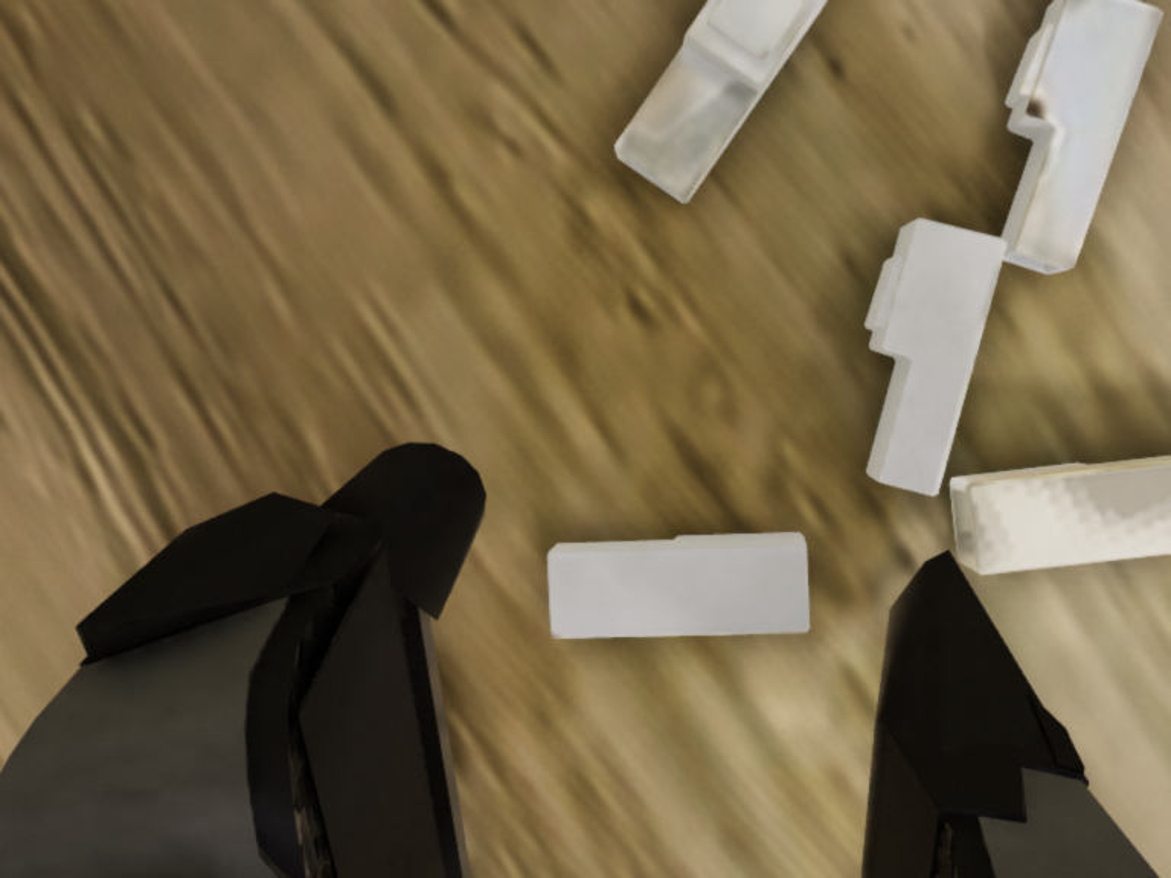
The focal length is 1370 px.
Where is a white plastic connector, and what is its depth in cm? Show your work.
Pixel: (598, 607)
Edges: (549, 590), (807, 582)
Size in the image = sqrt((807 - 549)^2 + (590 - 582)^2) = 258 px
Actual size: about 2.6 cm
Distance from the camera = focal length * actual size / size in the image = 1370 * 2.6 / 258 = 13.8 cm
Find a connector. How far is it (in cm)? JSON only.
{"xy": [1029, 505], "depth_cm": 13.2}
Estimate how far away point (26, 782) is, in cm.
8.2
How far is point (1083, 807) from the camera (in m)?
0.099
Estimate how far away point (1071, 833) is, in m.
0.097
